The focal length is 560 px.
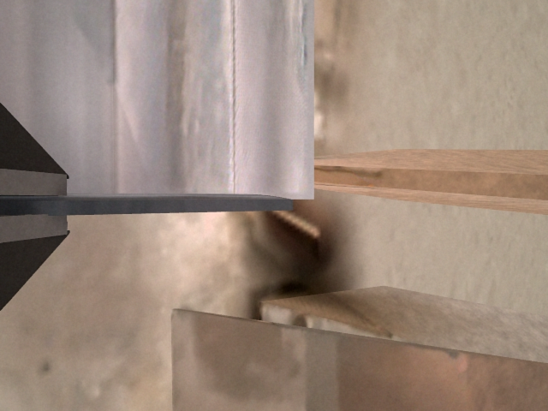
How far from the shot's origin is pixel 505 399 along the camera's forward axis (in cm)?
71.9

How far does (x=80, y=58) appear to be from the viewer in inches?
8.40

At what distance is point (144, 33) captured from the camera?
0.774ft

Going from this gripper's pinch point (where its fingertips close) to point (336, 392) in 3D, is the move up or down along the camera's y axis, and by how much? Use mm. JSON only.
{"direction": "down", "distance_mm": 295}

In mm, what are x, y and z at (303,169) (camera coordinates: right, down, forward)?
(16, -19, 303)

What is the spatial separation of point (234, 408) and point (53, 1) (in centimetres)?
92.9

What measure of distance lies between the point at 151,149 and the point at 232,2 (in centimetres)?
8.1

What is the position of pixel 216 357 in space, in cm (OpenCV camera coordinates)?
(-10.8, 28.5, 104.7)

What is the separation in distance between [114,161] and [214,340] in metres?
0.87

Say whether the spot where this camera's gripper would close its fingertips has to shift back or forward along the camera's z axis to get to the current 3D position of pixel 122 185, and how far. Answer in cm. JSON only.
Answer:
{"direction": "forward", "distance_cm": 6.5}

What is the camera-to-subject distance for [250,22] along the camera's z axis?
11.01 inches

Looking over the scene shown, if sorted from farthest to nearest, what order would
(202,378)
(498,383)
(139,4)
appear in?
(202,378)
(498,383)
(139,4)

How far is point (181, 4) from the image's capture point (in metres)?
0.25

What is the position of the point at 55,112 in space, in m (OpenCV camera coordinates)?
(-0.082, -0.035, 0.209)

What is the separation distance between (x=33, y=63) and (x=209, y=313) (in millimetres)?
903

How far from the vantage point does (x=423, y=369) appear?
789 millimetres

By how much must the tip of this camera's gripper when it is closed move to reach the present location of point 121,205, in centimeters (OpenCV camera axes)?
(2.8, 0.0, 0.2)

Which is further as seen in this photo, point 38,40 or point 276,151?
point 276,151

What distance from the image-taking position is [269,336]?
3.163 feet

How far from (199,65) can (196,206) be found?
0.10m

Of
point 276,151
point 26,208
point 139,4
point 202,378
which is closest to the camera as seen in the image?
point 26,208

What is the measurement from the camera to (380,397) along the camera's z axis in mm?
832

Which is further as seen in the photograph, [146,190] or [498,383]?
[498,383]

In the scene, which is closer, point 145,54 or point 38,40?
point 38,40

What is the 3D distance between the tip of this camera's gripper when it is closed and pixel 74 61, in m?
0.08

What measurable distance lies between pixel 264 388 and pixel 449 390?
33.9 centimetres

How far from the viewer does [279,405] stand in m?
0.95
